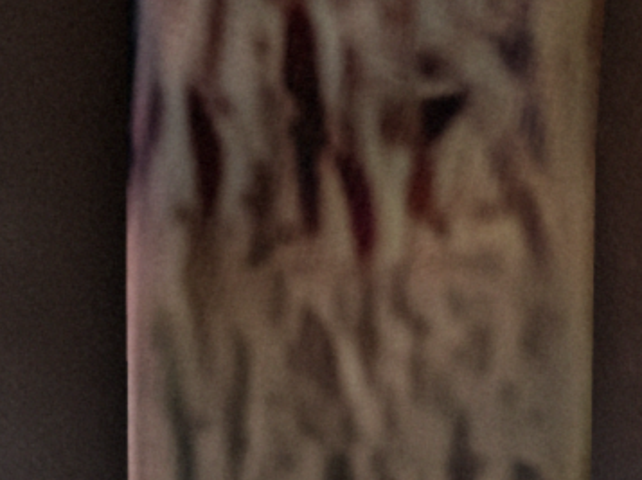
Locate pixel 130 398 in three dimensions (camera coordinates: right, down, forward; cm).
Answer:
(-2.3, 1.9, 15.4)

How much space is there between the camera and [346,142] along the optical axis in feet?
0.503

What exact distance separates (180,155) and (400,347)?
3.5 centimetres

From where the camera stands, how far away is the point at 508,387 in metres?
0.154

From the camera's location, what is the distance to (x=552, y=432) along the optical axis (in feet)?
0.508

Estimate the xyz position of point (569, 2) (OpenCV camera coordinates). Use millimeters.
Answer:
(30, -29, 153)

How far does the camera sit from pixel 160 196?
0.153 metres

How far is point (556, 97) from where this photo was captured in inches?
6.05

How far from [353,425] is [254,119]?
0.128 ft

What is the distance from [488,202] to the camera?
15.4cm

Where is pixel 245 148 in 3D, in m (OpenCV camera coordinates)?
(-0.009, -0.011, 0.153)

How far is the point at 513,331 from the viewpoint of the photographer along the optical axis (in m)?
0.154

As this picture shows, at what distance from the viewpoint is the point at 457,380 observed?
0.154 m

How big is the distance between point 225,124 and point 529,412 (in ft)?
0.166

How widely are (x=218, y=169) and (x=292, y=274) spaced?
15 mm

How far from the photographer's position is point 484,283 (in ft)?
0.506
